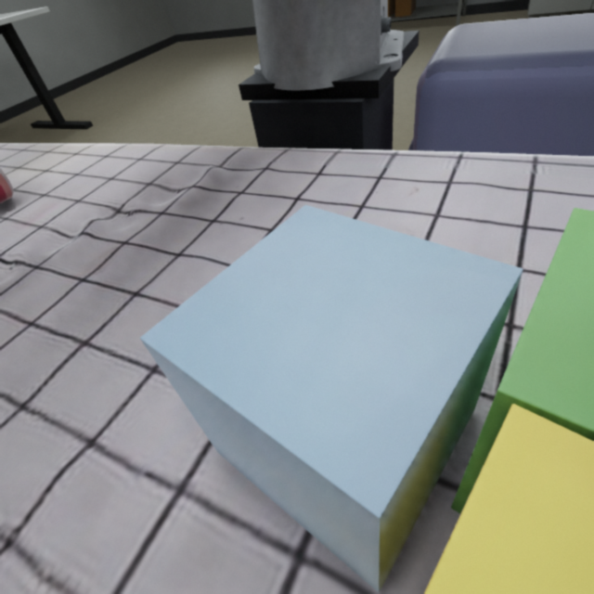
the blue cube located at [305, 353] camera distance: 87 millimetres
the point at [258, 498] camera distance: 135 millimetres
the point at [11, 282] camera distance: 257 millimetres
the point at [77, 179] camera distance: 365 millimetres
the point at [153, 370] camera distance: 182 millimetres
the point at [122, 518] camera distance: 135 millimetres
